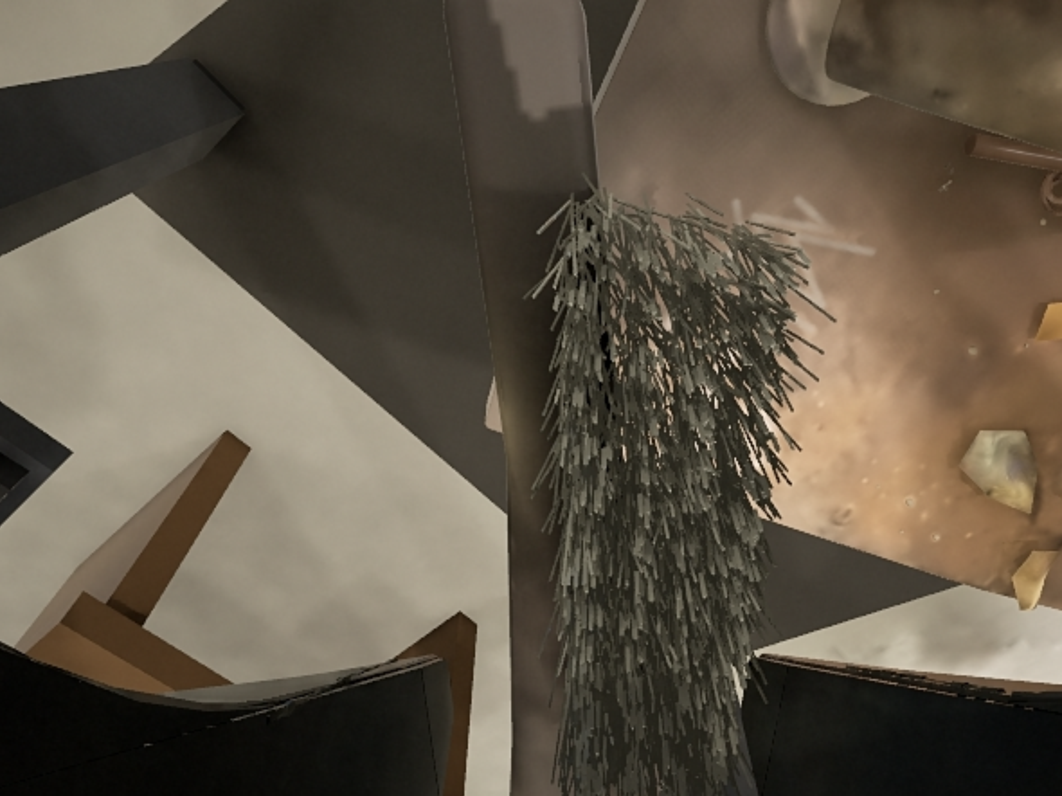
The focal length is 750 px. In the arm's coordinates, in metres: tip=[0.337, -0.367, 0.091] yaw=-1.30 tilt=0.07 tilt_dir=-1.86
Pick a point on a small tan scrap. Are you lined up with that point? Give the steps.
Small tan scrap: pixel (1028, 600)
Where the gripper would land: (592, 606)
Offset right in the picture ~ 0.185 m
Offset up in the picture ~ -0.127 m
Picture right, in the arm's axes = (cos(yaw), sin(yaw)) = (cos(-1.30), sin(-1.30)) = (0.267, -0.964)
Picture up, in the arm's axes = (-sin(yaw), cos(yaw)) = (0.964, 0.267)
Move = offset right * picture right + offset up * picture up = 0.185 * (0.267, -0.964) + (-0.127) * (0.964, 0.267) = (-0.073, -0.212) m
Goal = tip + move = (0.337, -0.367) + (-0.073, -0.212) = (0.264, -0.579) m
Distance to move = sqrt((-0.073)**2 + (-0.212)**2) = 0.224 m
Lined up (within 0.02 m)? 0.224 >= 0.02, so no
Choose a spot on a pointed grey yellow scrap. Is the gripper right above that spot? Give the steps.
Pointed grey yellow scrap: pixel (1003, 479)
Where the gripper would land: (592, 606)
Offset right in the picture ~ 0.159 m
Offset up in the picture ~ -0.072 m (measured parallel to the ground, though from here the point appears above the landing spot)
Picture right, in the arm's axes = (cos(yaw), sin(yaw)) = (cos(-1.30), sin(-1.30)) = (0.267, -0.964)
Picture up, in the arm's axes = (-sin(yaw), cos(yaw)) = (0.964, 0.267)
Move = offset right * picture right + offset up * picture up = 0.159 * (0.267, -0.964) + (-0.072) * (0.964, 0.267) = (-0.027, -0.172) m
Goal = tip + move = (0.337, -0.367) + (-0.027, -0.172) = (0.310, -0.539) m
Distance to move = sqrt((-0.027)**2 + (-0.172)**2) = 0.174 m
Lined up (within 0.02 m)? 0.174 >= 0.02, so no
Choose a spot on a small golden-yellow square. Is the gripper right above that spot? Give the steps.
Small golden-yellow square: pixel (1061, 323)
Where the gripper would land: (592, 606)
Offset right in the picture ~ 0.163 m
Offset up in the picture ~ -0.013 m (measured parallel to the ground, though from here the point appears above the landing spot)
Picture right, in the arm's axes = (cos(yaw), sin(yaw)) = (cos(-1.30), sin(-1.30)) = (0.267, -0.964)
Picture up, in the arm's axes = (-sin(yaw), cos(yaw)) = (0.964, 0.267)
Move = offset right * picture right + offset up * picture up = 0.163 * (0.267, -0.964) + (-0.013) * (0.964, 0.267) = (0.031, -0.161) m
Goal = tip + move = (0.337, -0.367) + (0.031, -0.161) = (0.368, -0.528) m
Distance to move = sqrt(0.031**2 + (-0.161)**2) = 0.164 m
Lined up (within 0.02 m)? 0.164 >= 0.02, so no
